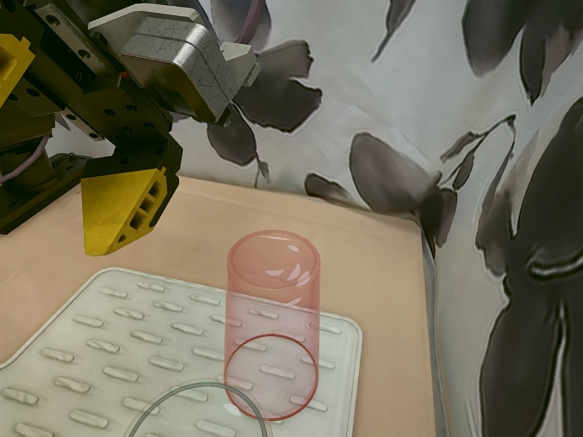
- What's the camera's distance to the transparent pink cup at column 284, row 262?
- 25.4 centimetres.
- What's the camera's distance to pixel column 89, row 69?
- 21.2 centimetres.
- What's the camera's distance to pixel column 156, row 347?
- 35.5 centimetres.
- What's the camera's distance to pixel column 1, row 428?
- 28.9 centimetres.
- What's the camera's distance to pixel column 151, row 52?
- 16.3 centimetres.
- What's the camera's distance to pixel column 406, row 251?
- 49.6 centimetres.
